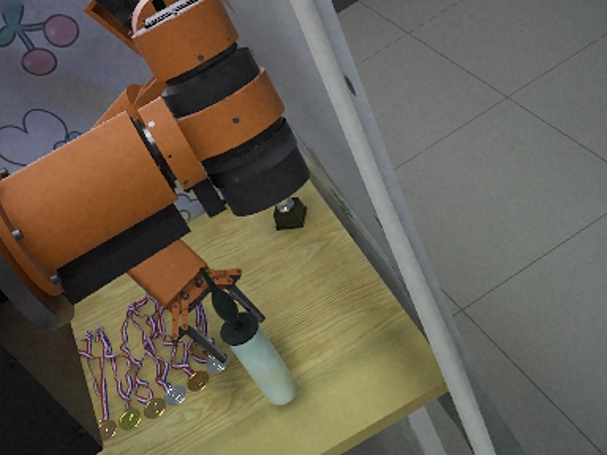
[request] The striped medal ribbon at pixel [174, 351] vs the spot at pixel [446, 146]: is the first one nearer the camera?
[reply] yes
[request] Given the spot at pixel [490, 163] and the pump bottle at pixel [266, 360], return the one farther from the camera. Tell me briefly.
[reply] Probably the spot at pixel [490, 163].
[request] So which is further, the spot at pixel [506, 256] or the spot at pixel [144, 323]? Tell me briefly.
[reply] My answer is the spot at pixel [506, 256].
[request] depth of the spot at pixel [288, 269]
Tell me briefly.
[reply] 4.6 feet or so.
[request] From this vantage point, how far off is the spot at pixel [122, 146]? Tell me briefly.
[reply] The camera is 2.1 feet from the spot at pixel [122, 146].
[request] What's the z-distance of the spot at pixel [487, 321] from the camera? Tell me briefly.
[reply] Estimated at 6.9 feet.
